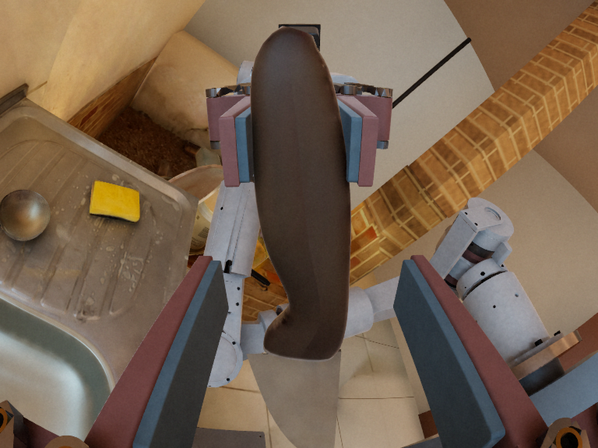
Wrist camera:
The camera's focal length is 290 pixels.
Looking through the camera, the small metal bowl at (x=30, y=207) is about 33.2 centimetres away.
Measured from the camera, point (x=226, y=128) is 7.4 centimetres away.
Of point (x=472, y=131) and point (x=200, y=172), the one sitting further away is point (x=200, y=172).
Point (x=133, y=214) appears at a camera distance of 49.3 centimetres.
